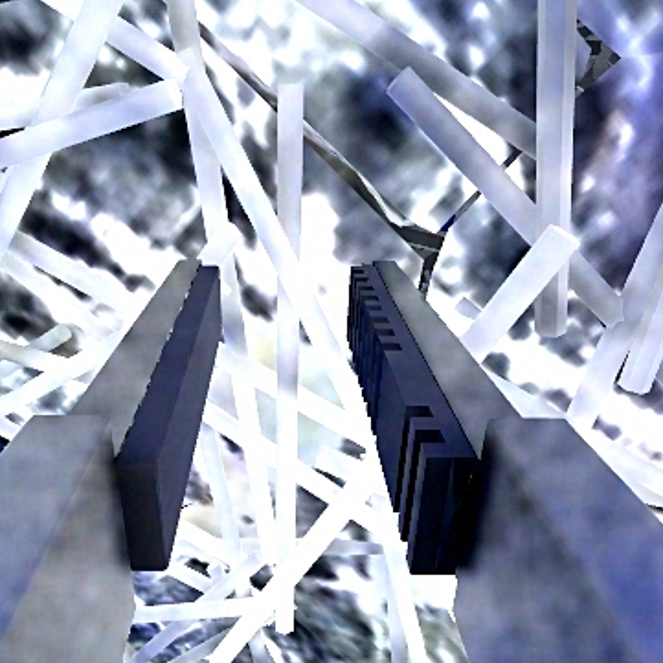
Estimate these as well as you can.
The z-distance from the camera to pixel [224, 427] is 12.3 centimeters.
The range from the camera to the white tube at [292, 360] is 10.1 centimeters.
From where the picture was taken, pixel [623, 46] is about 9.8 centimeters away.
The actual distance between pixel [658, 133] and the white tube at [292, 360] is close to 7.1 centimeters.
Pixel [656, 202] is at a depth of 10.9 centimeters.
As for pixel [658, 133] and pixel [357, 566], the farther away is pixel [357, 566].
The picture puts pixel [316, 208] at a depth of 10.9 centimeters.
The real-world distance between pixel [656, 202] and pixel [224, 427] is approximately 9.1 centimeters.
